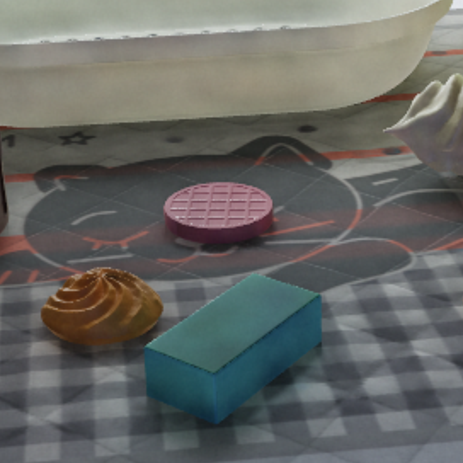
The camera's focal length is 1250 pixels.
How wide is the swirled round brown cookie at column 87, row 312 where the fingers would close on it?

4.0 centimetres

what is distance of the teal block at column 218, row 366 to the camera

37.2 centimetres

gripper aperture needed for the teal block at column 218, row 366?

3.3 centimetres

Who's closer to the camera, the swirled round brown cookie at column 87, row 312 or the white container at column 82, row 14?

the swirled round brown cookie

